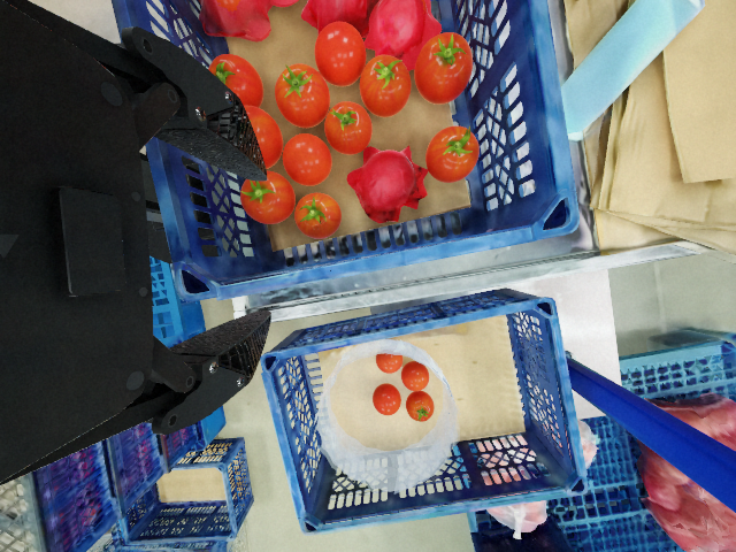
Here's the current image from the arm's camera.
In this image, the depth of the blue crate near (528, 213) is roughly 26.0 centimeters.
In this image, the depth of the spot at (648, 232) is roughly 35.3 centimeters.
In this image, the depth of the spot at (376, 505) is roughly 49.6 centimeters.
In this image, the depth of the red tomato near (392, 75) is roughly 29.2 centimeters.
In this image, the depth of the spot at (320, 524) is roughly 48.4 centimeters.
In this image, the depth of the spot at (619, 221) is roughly 35.7 centimeters.
